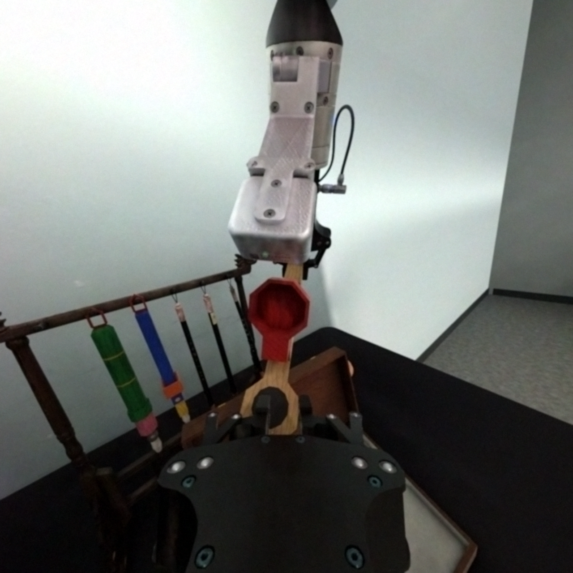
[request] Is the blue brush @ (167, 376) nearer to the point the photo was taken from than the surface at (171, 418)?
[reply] Yes
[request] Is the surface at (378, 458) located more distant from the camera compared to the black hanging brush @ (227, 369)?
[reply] No
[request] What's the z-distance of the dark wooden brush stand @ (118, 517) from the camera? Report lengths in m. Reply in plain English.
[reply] In camera coordinates, the dark wooden brush stand @ (118, 517) has a depth of 0.265 meters.
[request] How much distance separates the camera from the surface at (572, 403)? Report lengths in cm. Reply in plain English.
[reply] The surface at (572, 403) sits 102.3 centimeters from the camera.
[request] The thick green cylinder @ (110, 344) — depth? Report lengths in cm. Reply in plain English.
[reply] From the viewpoint of this photo, the thick green cylinder @ (110, 344) is 22.6 centimeters away.
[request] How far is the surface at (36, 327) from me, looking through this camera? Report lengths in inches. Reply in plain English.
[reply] The surface at (36, 327) has a depth from the camera of 7.5 inches.
